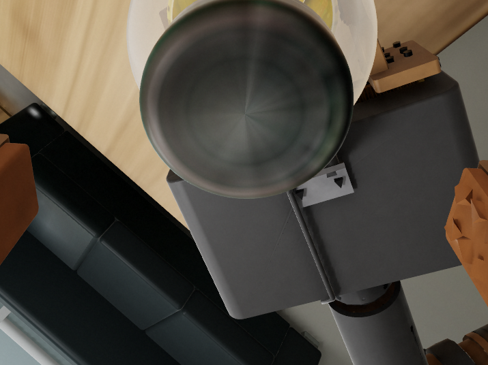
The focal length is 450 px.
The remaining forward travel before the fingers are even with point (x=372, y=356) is 0.12 meters.
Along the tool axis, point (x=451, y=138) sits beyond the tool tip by 0.12 meters.
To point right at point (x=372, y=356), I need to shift 0.07 meters right and 0.18 meters down.
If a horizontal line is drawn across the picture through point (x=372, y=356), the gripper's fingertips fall above it.
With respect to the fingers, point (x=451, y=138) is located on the right.
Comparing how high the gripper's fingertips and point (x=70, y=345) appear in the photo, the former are higher.
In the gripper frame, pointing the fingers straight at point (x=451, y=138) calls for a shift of 0.09 meters right and 0.05 meters down.
